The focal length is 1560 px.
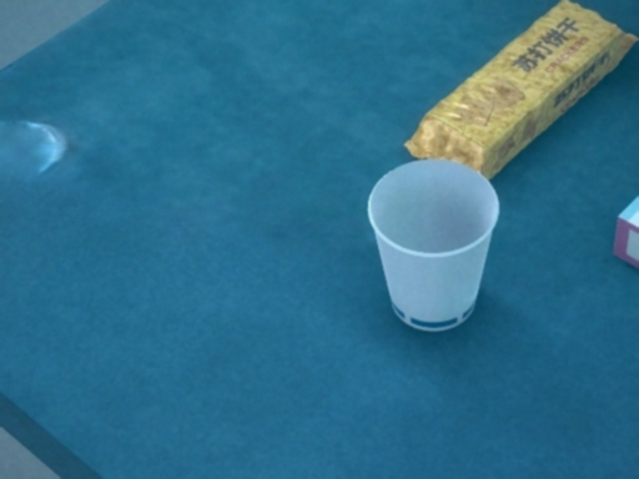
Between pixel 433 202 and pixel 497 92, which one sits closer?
pixel 433 202

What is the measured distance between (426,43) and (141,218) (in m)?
0.27

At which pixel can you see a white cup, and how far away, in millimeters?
(434,240), 1038 millimeters

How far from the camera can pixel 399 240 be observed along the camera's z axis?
1.03 meters

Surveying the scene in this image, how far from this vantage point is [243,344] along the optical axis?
1.02 meters

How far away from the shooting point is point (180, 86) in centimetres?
118.2

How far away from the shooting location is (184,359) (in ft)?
3.33

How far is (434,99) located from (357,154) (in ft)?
0.26

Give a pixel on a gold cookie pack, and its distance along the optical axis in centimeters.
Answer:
[558, 56], 112.7 centimeters

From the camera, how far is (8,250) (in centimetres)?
108.5

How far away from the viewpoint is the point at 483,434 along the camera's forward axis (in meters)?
0.96

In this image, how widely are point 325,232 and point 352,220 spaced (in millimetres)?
22

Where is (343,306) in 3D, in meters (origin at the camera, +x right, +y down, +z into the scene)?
(0.016, 0.044, 1.036)

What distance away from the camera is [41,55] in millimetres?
1214

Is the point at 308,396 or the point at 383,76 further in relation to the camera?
the point at 383,76

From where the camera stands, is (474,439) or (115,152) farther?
(115,152)

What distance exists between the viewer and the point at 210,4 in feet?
4.08

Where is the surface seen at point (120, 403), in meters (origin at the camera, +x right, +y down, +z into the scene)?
(-0.127, 0.105, 0.995)

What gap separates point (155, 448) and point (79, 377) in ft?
0.26
